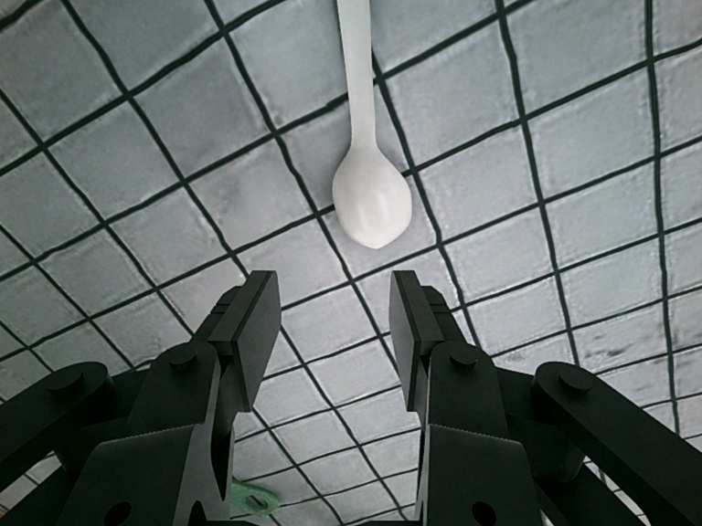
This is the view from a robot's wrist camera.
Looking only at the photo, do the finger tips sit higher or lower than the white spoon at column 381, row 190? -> Lower.
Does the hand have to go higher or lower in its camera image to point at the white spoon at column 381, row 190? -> Up.
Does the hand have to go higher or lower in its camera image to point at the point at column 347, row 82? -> Up.
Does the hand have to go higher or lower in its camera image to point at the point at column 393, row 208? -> Up.
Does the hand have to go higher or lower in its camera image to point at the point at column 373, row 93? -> Up.
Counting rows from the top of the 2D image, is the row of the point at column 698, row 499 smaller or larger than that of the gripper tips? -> Larger.
